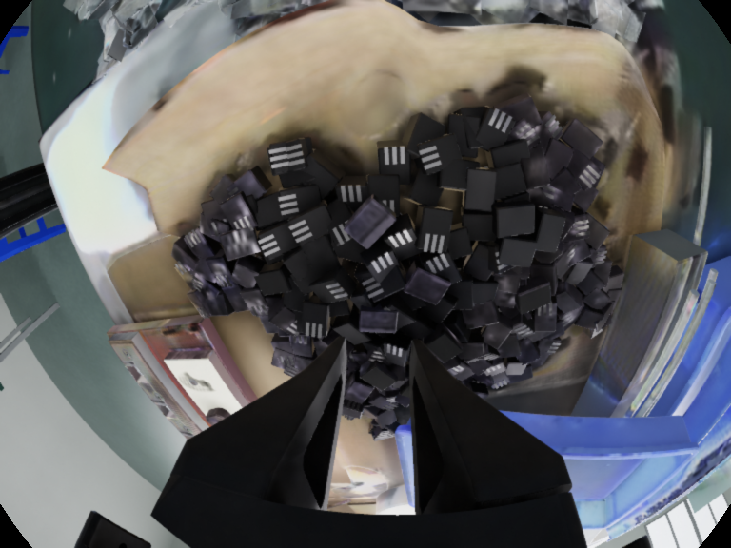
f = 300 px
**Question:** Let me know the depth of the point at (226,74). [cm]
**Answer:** 7.8 centimetres.

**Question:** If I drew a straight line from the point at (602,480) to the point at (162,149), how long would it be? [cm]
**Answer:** 38.6 centimetres.

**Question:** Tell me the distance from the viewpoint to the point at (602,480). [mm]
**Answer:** 155 millimetres.

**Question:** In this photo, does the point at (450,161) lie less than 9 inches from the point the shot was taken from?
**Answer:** Yes.

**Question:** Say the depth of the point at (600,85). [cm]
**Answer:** 8.9 centimetres.

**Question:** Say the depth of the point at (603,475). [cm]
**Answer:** 15.2 centimetres.

